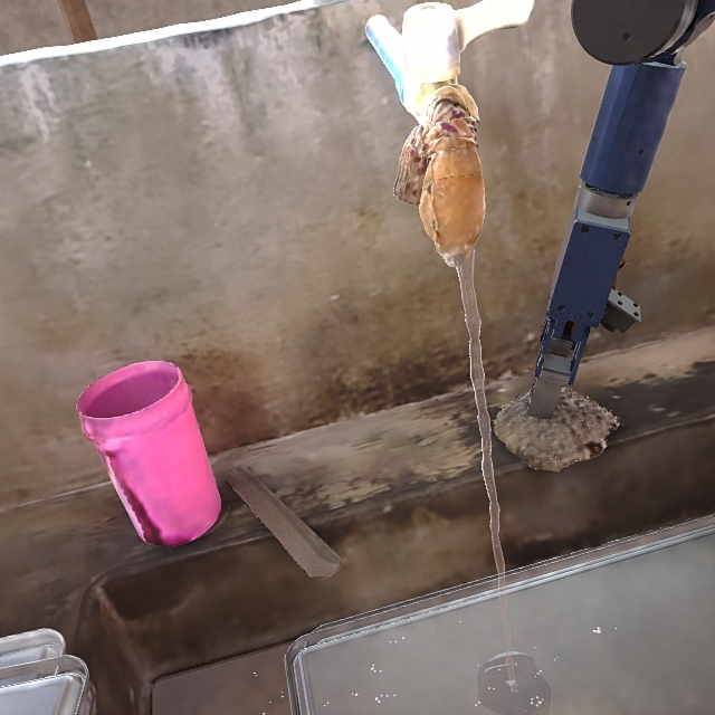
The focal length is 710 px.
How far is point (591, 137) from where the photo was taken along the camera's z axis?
0.514 metres

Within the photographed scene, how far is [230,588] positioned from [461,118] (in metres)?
0.451

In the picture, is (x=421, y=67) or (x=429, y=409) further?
(x=429, y=409)

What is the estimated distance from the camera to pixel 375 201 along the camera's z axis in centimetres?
64.5

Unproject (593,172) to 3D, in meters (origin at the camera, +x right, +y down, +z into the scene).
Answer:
(0.170, -0.133, 0.514)

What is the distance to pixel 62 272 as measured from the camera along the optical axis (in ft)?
2.035

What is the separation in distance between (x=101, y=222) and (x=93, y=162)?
5.1 centimetres

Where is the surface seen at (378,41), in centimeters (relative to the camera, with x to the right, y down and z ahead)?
(1.5, -22.9, 51.8)

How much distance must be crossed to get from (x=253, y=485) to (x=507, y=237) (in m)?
0.339

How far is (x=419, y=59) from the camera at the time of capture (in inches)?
14.22

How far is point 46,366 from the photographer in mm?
657

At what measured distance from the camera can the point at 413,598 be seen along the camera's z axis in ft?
2.209

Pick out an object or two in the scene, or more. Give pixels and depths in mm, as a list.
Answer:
- flat grey-brown strip (272, 515): 632 mm
- grey steel wool scrubber (564, 446): 620 mm
- lumpy brown tap spout (444, 135): 364 mm
- blue pipe (378, 25): 543 mm
- pink cup (146, 422): 558 mm
- white tap (442, 41): 357 mm

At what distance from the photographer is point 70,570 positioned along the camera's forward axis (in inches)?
24.49

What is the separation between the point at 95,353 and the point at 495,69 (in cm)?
43.7

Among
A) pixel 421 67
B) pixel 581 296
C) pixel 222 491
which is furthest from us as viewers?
pixel 222 491

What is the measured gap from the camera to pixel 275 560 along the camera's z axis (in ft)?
2.046

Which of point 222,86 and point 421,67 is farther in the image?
point 222,86
